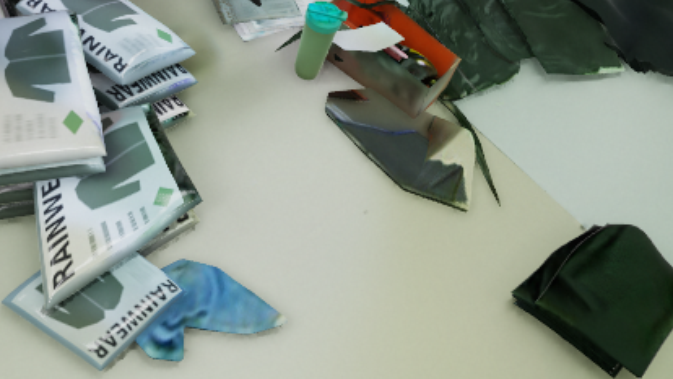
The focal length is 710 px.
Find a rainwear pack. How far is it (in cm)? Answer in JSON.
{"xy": [77, 236], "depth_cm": 121.2}
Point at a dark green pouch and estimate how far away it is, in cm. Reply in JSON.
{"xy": [577, 51], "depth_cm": 179.1}
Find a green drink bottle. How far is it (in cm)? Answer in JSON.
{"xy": [308, 52], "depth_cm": 153.7}
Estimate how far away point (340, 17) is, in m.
1.46
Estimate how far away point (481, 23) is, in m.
1.76
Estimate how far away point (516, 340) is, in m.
1.41
